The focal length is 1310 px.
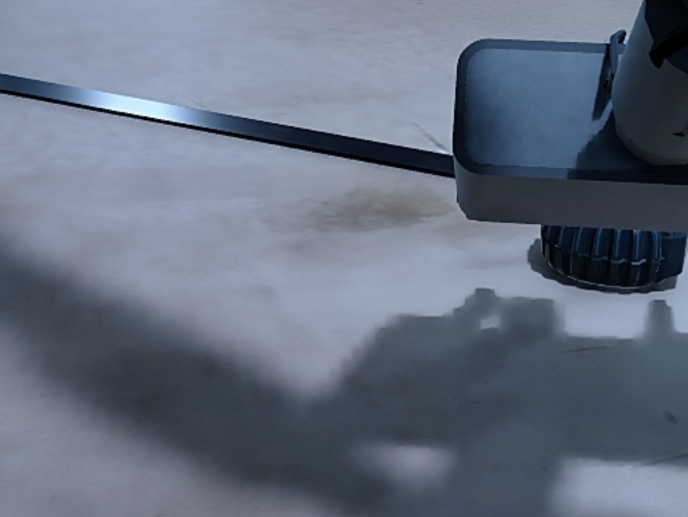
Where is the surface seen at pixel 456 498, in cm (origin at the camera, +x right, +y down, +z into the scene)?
(4.1, 8.8, 48.0)

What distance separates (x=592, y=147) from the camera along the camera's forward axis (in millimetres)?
443

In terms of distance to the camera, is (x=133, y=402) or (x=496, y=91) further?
(x=133, y=402)

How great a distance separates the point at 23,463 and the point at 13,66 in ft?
1.715

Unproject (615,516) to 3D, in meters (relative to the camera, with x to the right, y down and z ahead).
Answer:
(0.098, 0.093, 0.472)

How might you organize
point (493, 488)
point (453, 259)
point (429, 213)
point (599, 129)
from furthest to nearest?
1. point (429, 213)
2. point (453, 259)
3. point (493, 488)
4. point (599, 129)

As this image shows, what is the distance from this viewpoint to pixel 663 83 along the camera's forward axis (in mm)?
360

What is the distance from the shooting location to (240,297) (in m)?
0.624

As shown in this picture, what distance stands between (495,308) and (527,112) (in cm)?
18.7

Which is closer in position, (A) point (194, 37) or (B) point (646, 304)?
(B) point (646, 304)

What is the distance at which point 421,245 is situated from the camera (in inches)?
26.84

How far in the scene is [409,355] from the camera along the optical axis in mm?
576

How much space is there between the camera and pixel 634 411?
537 millimetres

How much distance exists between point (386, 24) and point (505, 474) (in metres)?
0.647

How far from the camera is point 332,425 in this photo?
523 millimetres

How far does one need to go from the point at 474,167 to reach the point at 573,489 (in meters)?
0.131

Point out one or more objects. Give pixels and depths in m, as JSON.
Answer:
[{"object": "long black ruler", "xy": [152, 108], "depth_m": 0.863}]

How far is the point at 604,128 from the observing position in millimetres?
444
